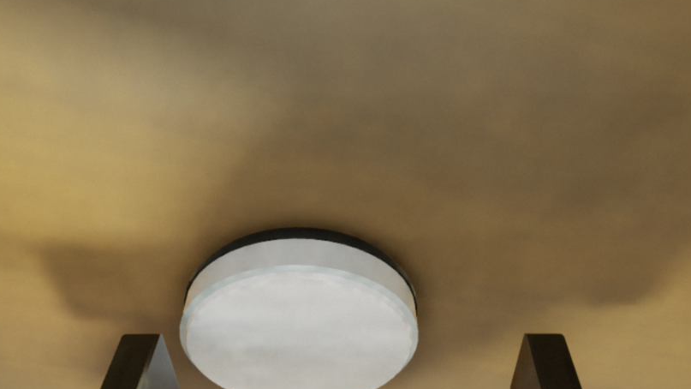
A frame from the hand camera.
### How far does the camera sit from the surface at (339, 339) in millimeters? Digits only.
134

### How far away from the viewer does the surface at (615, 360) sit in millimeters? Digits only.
167

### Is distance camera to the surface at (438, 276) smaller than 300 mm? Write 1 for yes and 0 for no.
1

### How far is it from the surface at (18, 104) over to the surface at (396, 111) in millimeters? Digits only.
70

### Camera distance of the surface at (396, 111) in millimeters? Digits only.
107

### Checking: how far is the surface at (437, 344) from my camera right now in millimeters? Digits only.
160

